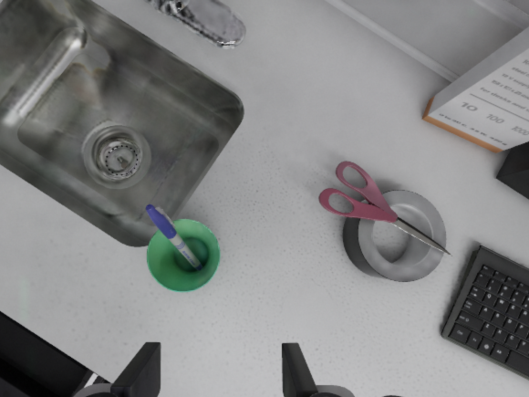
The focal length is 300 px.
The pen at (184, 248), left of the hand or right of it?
Left
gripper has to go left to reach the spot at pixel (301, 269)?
No
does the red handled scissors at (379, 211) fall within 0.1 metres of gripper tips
No
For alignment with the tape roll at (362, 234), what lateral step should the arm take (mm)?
157 millimetres to the right
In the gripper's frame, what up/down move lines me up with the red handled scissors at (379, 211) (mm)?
73 millimetres up
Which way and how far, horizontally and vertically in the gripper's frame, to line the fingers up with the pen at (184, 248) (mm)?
58 millimetres to the left; 29 millimetres up
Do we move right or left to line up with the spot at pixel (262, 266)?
Right
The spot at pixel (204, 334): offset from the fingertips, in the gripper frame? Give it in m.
0.040 metres to the left; 0.088 metres down; 0.258 metres forward
